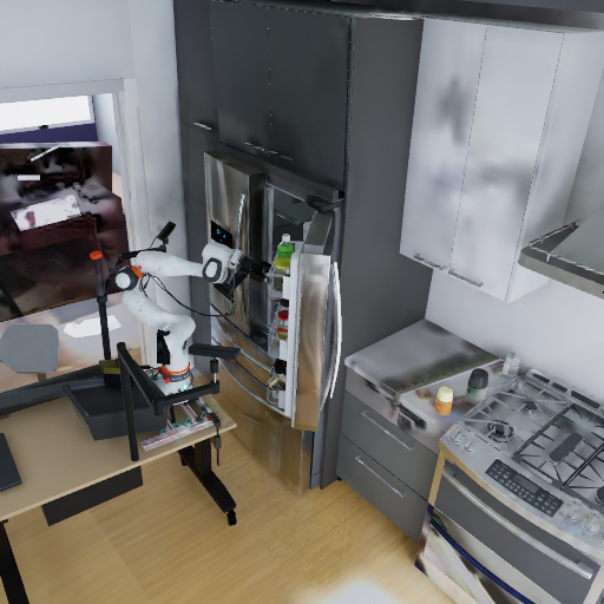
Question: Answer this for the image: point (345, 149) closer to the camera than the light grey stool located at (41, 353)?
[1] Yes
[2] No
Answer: 1

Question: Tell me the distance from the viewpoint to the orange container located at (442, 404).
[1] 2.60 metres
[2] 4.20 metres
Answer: 1

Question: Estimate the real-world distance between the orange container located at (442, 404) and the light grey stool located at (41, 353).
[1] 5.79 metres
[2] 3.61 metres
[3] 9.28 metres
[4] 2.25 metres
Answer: 4

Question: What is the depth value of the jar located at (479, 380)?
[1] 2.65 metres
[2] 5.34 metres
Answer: 1

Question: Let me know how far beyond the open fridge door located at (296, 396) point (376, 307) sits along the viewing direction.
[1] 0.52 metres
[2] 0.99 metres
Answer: 1

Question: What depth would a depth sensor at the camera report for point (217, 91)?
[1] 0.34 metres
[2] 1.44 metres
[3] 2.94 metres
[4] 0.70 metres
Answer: 3

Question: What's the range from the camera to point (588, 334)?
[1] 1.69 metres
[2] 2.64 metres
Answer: 2

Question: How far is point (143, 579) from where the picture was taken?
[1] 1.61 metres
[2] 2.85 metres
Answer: 2

